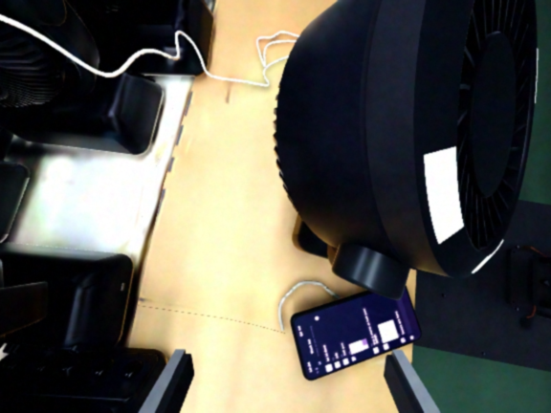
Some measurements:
the black fan at (418, 104) z distance from camera: 6.7 cm
depth reading for the spot at pixel (456, 282): 64.4 cm
the smartphone at (323, 329) distance from viewpoint: 26.8 cm
far object the spot at pixel (459, 320) vs the spot at pixel (195, 283): the spot at pixel (459, 320)
the spot at pixel (286, 357) camera depth: 29.0 cm
